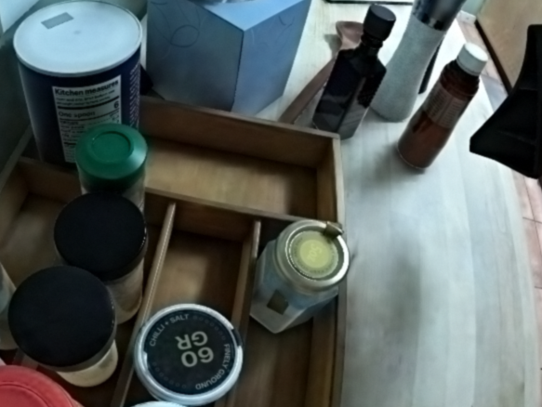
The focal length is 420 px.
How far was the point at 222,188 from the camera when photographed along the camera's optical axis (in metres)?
0.364

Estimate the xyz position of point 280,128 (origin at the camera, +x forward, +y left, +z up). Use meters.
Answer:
(0.362, -0.009, 0.065)

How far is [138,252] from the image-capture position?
0.201 metres

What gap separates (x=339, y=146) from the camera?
0.367m

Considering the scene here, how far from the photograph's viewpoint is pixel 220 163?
37.9cm

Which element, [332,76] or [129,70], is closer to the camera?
[129,70]

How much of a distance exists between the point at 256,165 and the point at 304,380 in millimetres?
196

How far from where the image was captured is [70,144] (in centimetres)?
25.9

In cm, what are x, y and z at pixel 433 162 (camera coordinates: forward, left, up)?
(46.7, -19.3, 3.9)

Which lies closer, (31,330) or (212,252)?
(31,330)

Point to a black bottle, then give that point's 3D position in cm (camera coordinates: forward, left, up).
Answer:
[351, 97], at (38.2, -7.9, 9.6)

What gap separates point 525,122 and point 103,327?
0.297m

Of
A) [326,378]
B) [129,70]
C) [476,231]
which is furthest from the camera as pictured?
[476,231]

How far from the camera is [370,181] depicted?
425 millimetres

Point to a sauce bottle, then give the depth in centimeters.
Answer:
(442, 114), 39.4 centimeters

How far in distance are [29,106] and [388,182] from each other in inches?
13.66

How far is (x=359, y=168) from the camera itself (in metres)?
0.431

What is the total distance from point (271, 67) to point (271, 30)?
0.053 m

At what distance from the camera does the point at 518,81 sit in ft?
0.824
